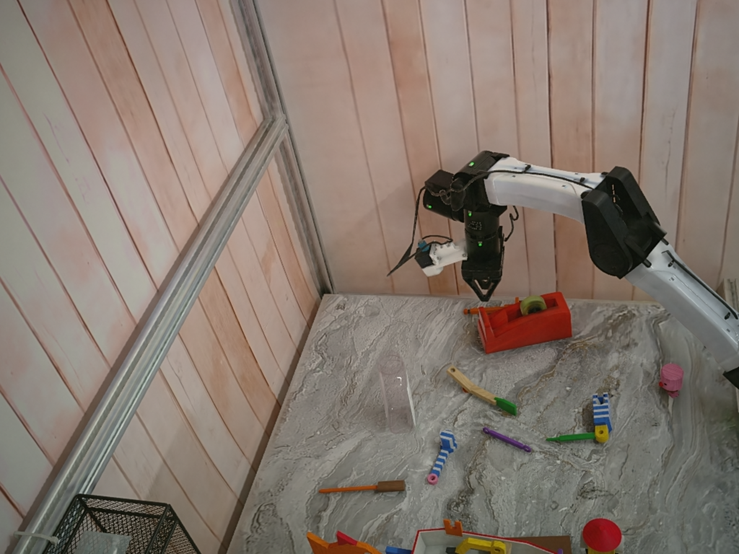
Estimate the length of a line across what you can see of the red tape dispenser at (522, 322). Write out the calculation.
True size ≈ 15.8 cm
Opposite edges: (478, 331), (570, 313)
Apparent size = sqrt((570 - 478)^2 + (331 - 313)^2) = 94 px
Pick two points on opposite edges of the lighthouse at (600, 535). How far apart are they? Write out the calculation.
True size ≈ 4.6 cm
Opposite edges: (580, 535), (623, 535)
Apparent size = 623 - 580 = 43 px
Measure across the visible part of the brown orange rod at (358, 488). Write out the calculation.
True size ≈ 13.5 cm
Opposite edges: (319, 491), (405, 485)
Apparent size = sqrt((405 - 319)^2 + (491 - 485)^2) = 86 px
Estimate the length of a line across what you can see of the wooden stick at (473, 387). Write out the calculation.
True size ≈ 13.2 cm
Opposite edges: (446, 370), (515, 414)
Apparent size = sqrt((515 - 446)^2 + (414 - 370)^2) = 82 px
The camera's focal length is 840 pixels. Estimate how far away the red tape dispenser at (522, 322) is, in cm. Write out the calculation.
Distance from the camera = focal length * true size / apparent size = 840 * 15.8 / 94 = 141.2 cm
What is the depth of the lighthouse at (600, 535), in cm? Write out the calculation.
Distance from the camera = focal length * true size / apparent size = 840 * 4.6 / 43 = 89.9 cm
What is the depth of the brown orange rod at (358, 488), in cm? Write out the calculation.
Distance from the camera = focal length * true size / apparent size = 840 * 13.5 / 86 = 131.9 cm
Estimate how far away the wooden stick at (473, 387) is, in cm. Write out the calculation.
Distance from the camera = focal length * true size / apparent size = 840 * 13.2 / 82 = 135.2 cm
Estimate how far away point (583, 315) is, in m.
1.461
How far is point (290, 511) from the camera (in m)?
1.266
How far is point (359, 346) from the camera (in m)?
1.499
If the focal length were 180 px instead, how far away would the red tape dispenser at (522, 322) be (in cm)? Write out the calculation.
Distance from the camera = focal length * true size / apparent size = 180 * 15.8 / 94 = 30.3 cm
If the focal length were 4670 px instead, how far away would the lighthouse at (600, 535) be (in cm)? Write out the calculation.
Distance from the camera = focal length * true size / apparent size = 4670 * 4.6 / 43 = 499.6 cm
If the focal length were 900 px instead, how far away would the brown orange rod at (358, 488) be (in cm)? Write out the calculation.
Distance from the camera = focal length * true size / apparent size = 900 * 13.5 / 86 = 141.3 cm
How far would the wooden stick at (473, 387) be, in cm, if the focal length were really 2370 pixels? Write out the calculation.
Distance from the camera = focal length * true size / apparent size = 2370 * 13.2 / 82 = 381.5 cm
